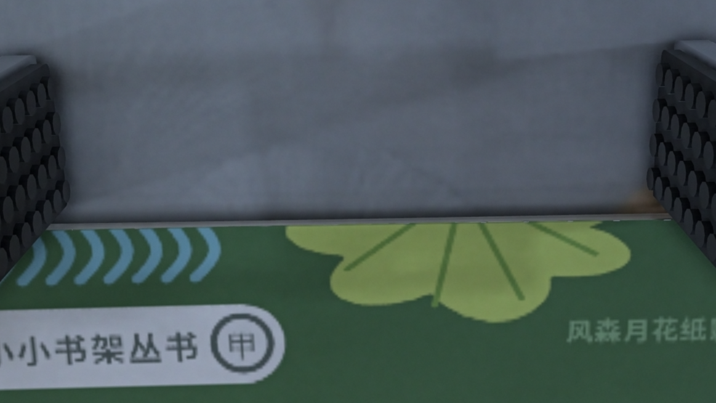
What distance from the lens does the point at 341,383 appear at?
129mm

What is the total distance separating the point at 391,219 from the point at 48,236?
47 millimetres

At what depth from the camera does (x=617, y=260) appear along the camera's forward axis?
12.4 centimetres

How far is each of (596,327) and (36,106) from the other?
0.080 meters

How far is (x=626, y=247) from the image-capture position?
0.123 m

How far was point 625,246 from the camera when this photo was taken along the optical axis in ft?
0.404

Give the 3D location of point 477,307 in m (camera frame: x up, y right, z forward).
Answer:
(-0.015, 0.016, 0.126)

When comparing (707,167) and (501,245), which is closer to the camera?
(707,167)

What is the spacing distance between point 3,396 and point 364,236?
56mm

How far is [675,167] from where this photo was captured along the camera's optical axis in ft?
0.371

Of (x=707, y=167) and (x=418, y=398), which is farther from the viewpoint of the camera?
(x=418, y=398)

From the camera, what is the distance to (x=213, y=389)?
12.9 centimetres

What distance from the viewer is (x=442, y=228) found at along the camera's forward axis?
0.406ft

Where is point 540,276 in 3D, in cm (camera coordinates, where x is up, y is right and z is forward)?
(-1.0, 2.5, 12.5)

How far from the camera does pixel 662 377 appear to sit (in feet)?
0.417

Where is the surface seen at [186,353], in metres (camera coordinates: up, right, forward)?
(-0.021, -0.024, 0.128)

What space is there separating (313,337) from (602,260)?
4.1 cm

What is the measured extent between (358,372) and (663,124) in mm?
53

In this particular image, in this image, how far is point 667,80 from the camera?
0.115m

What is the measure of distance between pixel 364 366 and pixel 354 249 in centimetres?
1.7
